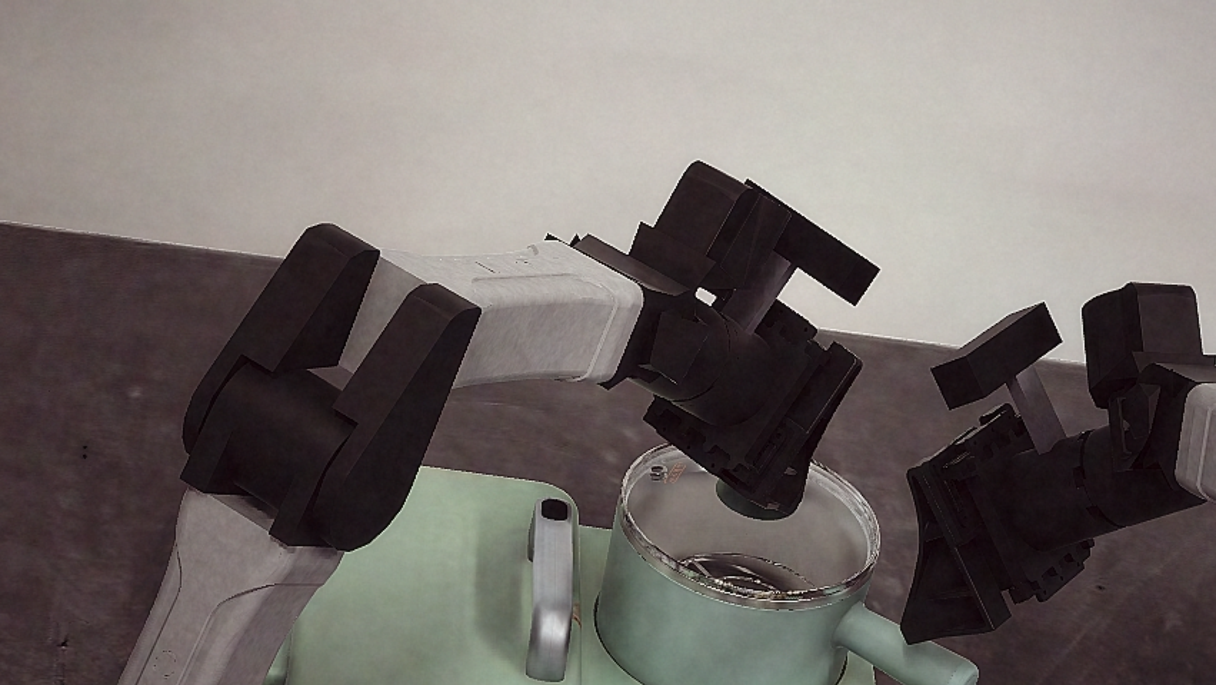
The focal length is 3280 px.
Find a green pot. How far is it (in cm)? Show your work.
Position in the image: (728, 662)
Endpoints: (600, 589), (978, 671)
Apparent size = √((978 − 600)² + (671 − 589)²) = 387 px
True size ≈ 22.8 cm
Depth = focal length × true size ÷ apparent size = 3280 × 22.8 ÷ 387 = 193.2 cm
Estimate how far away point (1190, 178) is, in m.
2.384
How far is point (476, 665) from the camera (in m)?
1.855
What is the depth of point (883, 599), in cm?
214.8
